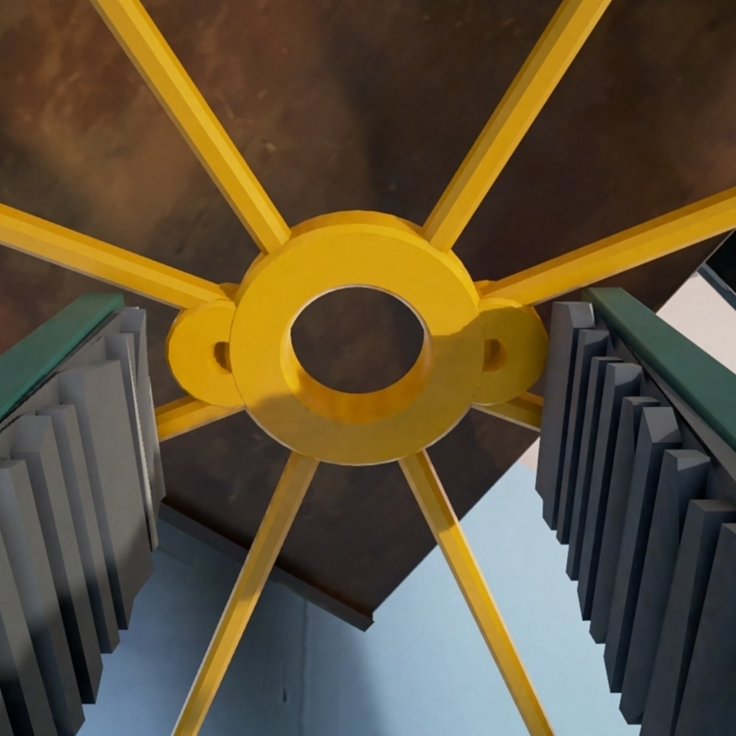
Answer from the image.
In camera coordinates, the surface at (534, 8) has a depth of 0.260 meters.
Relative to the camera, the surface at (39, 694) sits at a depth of 0.047 meters.
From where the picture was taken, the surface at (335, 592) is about 0.364 meters away.
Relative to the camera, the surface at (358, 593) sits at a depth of 0.364 meters.
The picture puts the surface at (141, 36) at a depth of 0.065 meters.
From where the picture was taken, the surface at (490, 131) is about 0.070 meters away.
